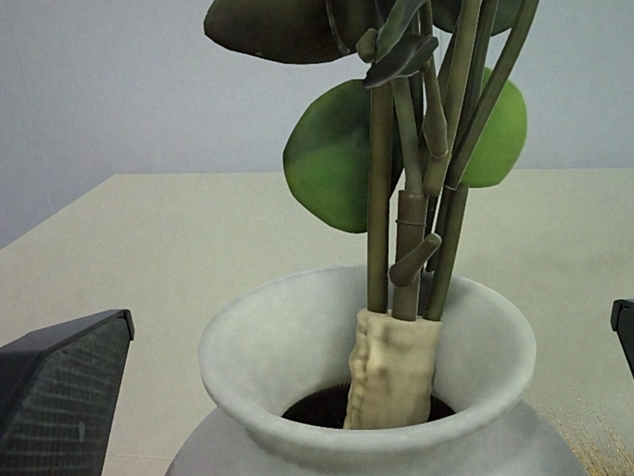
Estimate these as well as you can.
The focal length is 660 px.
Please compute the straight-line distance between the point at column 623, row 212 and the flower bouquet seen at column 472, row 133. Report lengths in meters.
Roughly 0.442 m in a straight line.

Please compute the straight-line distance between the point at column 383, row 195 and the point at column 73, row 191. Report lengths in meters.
Roughly 0.663 m in a straight line.

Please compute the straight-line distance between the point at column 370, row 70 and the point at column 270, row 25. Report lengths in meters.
Roughly 0.024 m in a straight line.

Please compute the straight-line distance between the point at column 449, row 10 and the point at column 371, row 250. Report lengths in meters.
Roughly 0.046 m in a straight line.

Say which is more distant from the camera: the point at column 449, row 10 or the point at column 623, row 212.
It's the point at column 623, row 212.

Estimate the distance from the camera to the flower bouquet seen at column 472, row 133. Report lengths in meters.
The flower bouquet seen at column 472, row 133 sits about 0.099 m away.

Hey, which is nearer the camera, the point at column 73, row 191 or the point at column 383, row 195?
That would be the point at column 383, row 195.

